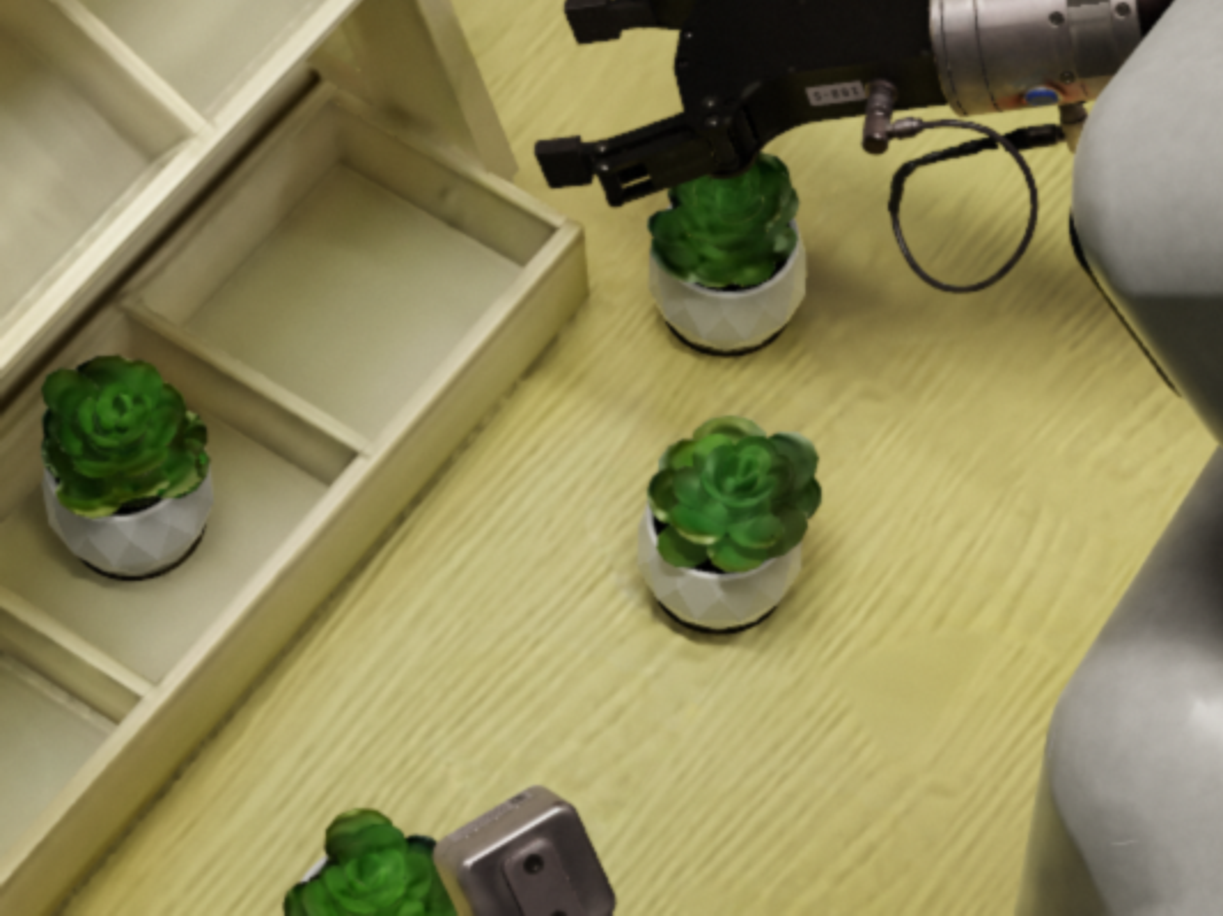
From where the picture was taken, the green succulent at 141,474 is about 1.42 meters away.
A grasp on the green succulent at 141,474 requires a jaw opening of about 0.06 meters.
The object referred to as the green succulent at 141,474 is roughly 0.09 meters long.
